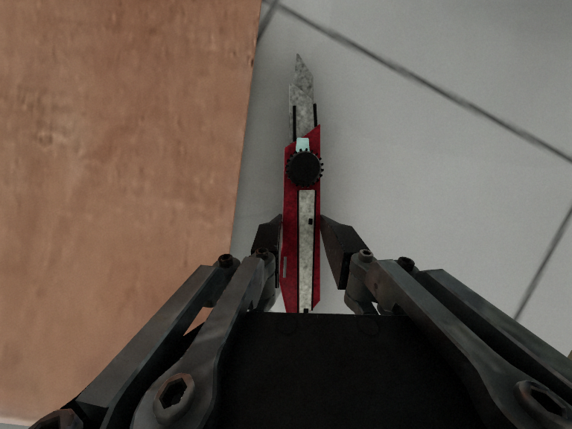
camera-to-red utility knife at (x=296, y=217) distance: 128mm
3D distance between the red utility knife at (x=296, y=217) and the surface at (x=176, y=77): 149mm
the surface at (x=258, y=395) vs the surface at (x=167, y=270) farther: the surface at (x=167, y=270)
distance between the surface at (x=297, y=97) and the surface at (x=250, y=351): 144mm
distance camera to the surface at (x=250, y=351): 38mm
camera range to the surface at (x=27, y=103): 145mm
